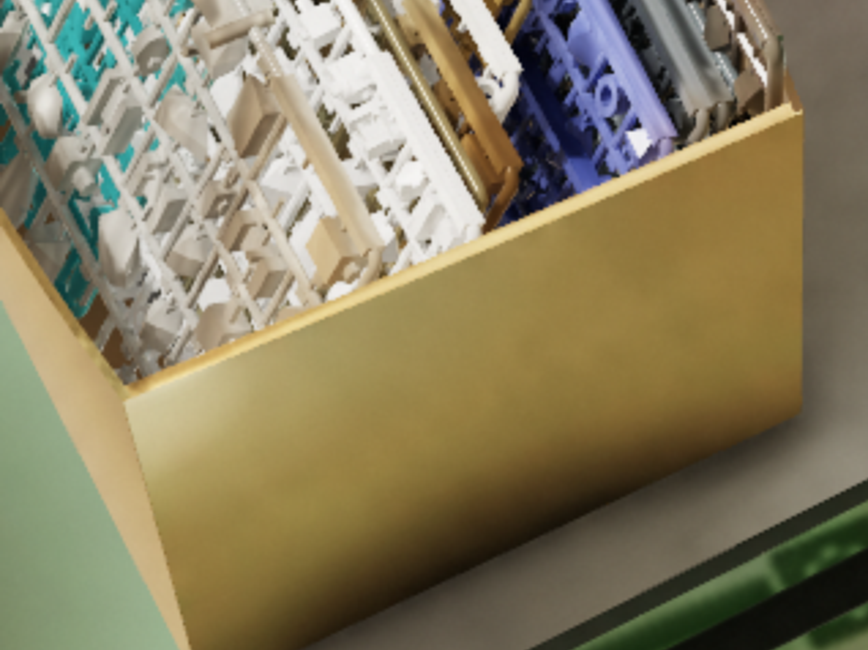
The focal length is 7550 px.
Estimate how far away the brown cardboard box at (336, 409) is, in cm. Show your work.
Physical size ~ 20.3 cm
Endpoints: (79, 455), (801, 326)
Size in the image = sqrt((801 - 79)**2 + (455 - 326)**2) = 733 px
Depth = focal length * physical size / size in the image = 7550 * 20.3 / 733 = 209.1 cm
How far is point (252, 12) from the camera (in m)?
2.03
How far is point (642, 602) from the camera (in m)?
2.11
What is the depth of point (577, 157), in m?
2.05
